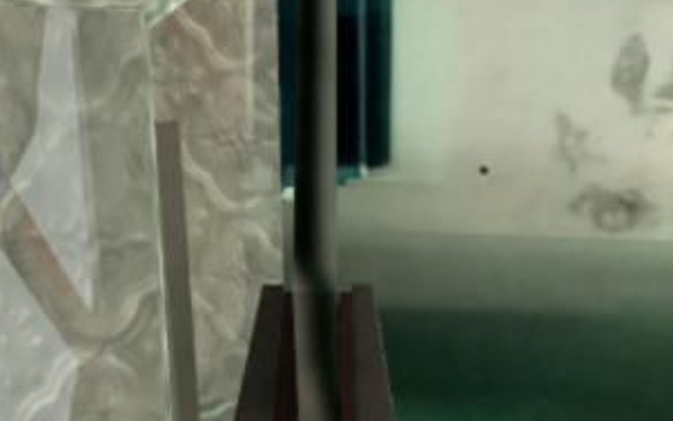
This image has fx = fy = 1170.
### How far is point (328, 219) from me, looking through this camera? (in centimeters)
The depth is 13.5 cm.

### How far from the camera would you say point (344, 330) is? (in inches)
Roughly 7.0 in from the viewpoint.

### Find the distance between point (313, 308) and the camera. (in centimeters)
I'd estimate 13.4 cm.

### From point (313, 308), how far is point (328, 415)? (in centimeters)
roughly 2.6 cm

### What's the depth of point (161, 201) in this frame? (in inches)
That's 8.2 in.

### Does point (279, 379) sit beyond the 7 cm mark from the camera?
yes

